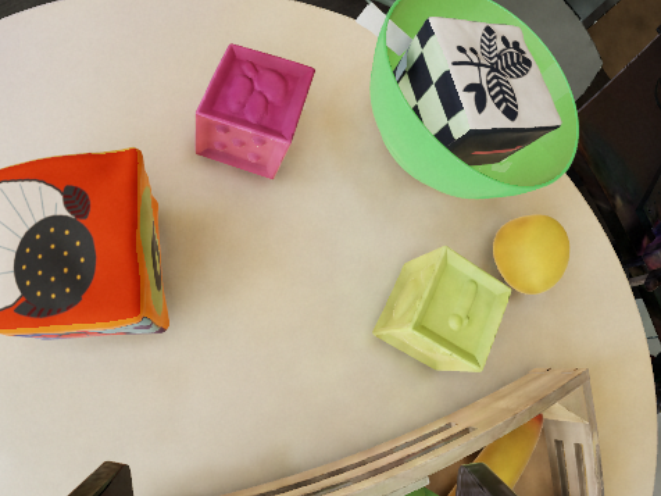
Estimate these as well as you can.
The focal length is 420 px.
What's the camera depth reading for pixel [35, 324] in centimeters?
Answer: about 13.9 cm
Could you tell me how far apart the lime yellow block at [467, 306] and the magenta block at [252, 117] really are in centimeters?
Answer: about 15.7 cm
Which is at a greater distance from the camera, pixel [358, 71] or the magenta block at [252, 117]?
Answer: pixel [358, 71]
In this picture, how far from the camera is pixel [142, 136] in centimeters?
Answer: about 24.9 cm
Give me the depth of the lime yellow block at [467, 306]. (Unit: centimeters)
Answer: about 22.8 cm
